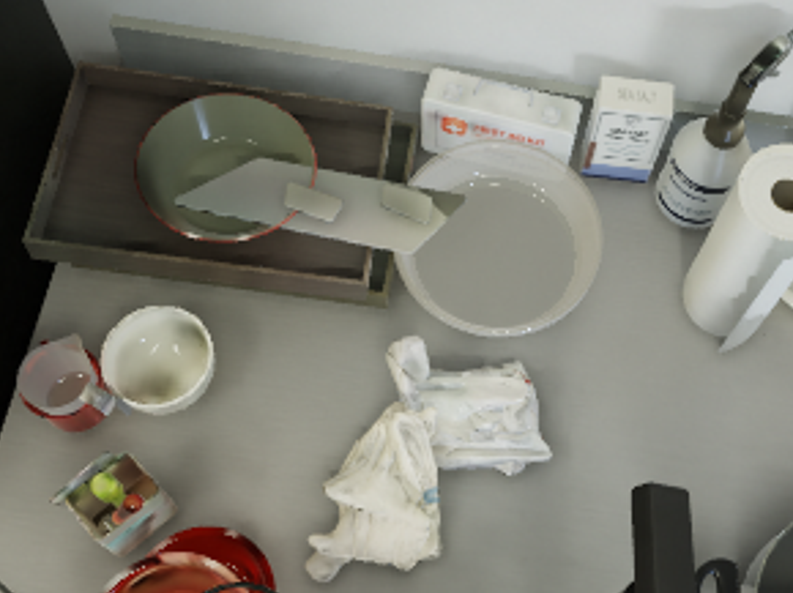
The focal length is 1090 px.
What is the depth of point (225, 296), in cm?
137.3
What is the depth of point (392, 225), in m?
1.33
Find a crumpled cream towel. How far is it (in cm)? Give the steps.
Position in the image: (400, 501)
Endpoints: (322, 493), (437, 488)
Size in pixels = sqrt((437 - 322)^2 + (493 - 488)^2) = 115 px
Real size: about 12.9 cm
Distance from the camera = focal length * real size / size in pixels = 1090 * 12.9 / 115 = 122.3 cm
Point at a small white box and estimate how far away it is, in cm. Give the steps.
Position in the image: (504, 116)
Endpoints: (421, 106), (573, 142)
Size in pixels = sqrt((573 - 421)^2 + (142 - 106)^2) = 156 px
Real size: about 19.9 cm
Distance from the camera = focal length * real size / size in pixels = 1090 * 19.9 / 156 = 139.0 cm
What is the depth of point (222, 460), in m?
1.29
